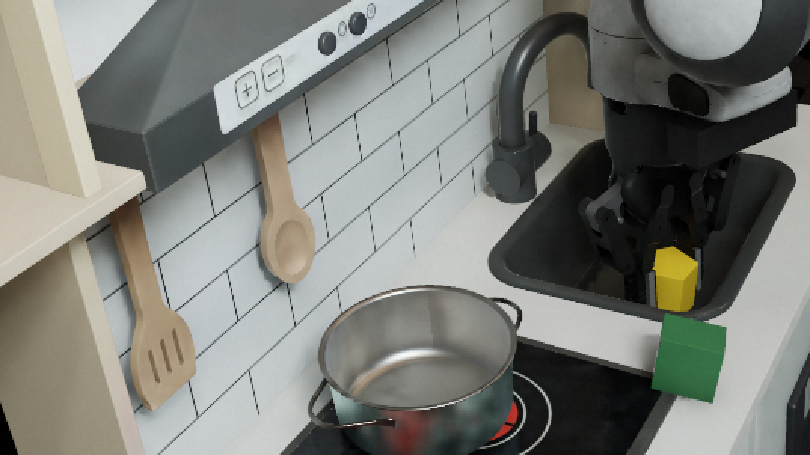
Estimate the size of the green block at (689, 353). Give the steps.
Physical size ≈ 4.6 cm
Edge pixels: (680, 396), (697, 320)
Size in pixels = √((697 - 680)² + (396 - 320)²) = 78 px
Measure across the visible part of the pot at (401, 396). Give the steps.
Physical size ≈ 11.6 cm
Edge pixels: (318, 360), (512, 381)
Size in pixels = √((512 - 318)² + (381 - 360)²) = 195 px
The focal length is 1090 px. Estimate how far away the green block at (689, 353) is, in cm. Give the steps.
Depth = focal length × physical size / size in pixels = 1090 × 4.6 / 78 = 64.3 cm
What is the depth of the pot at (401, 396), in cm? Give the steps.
Depth = focal length × physical size / size in pixels = 1090 × 11.6 / 195 = 64.8 cm
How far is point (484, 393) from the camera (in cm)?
61.7
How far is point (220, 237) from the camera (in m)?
0.647
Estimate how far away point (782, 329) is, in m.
0.706
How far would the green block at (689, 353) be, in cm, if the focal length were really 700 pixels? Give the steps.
Depth = focal length × physical size / size in pixels = 700 × 4.6 / 78 = 41.3 cm
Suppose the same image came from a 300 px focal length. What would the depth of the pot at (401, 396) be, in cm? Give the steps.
Depth = focal length × physical size / size in pixels = 300 × 11.6 / 195 = 17.8 cm
